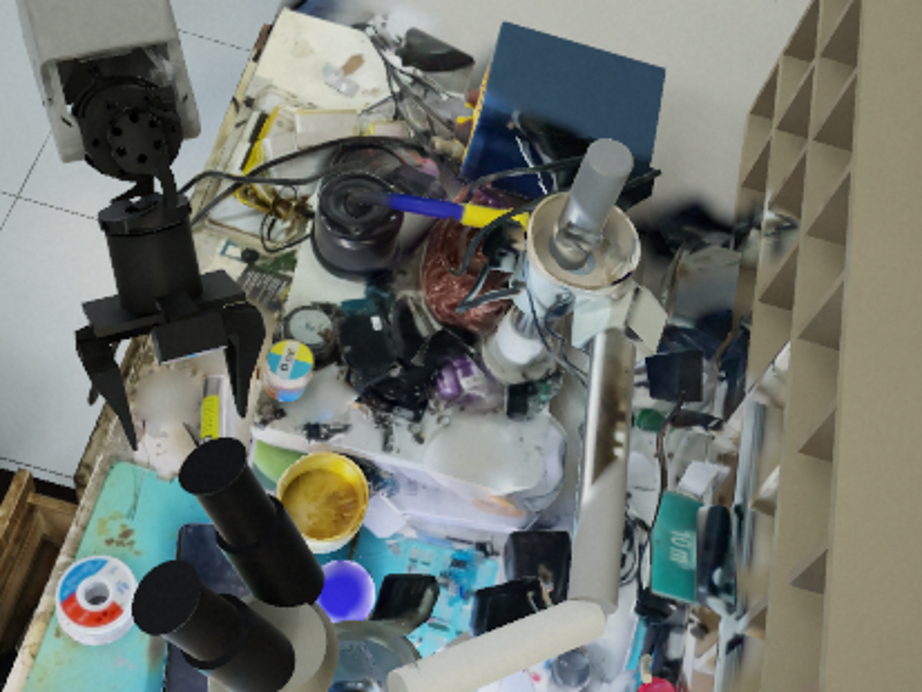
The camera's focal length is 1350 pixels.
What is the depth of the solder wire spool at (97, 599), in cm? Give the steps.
Physical span ≈ 6.2 cm
Endpoints: (97, 556), (97, 645)
Apparent span = 645 - 556 = 89 px
Depth = focal length × physical span / apparent span = 1350 × 6.2 / 89 = 94.0 cm
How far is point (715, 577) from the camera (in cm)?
96.0
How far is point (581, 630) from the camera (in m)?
0.822
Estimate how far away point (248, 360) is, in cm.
93.7
